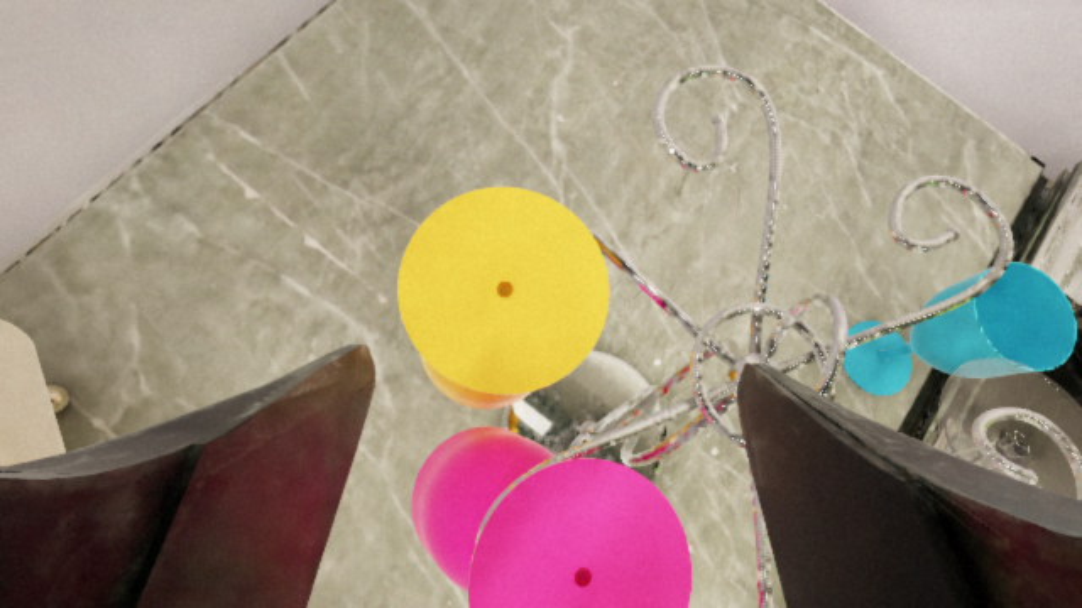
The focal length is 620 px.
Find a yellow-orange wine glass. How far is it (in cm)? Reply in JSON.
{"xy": [514, 287], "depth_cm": 22.2}
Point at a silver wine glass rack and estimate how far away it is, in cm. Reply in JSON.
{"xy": [570, 412], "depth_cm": 53.0}
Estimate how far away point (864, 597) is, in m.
0.093
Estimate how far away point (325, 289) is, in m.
0.550
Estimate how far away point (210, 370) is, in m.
0.517
